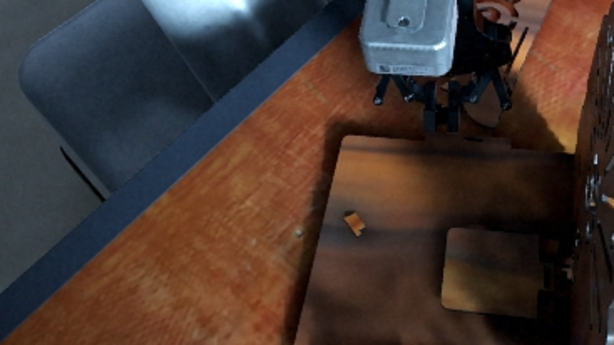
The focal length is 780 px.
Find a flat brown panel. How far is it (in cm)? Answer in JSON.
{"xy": [502, 257], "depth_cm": 50.3}
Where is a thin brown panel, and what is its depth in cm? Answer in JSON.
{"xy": [552, 253], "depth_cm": 50.1}
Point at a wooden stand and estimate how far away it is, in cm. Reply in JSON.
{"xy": [397, 329], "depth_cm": 49.7}
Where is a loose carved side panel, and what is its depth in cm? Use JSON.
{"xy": [532, 19], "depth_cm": 65.0}
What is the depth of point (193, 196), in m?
0.603
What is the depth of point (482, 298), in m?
0.488
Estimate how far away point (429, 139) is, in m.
0.580
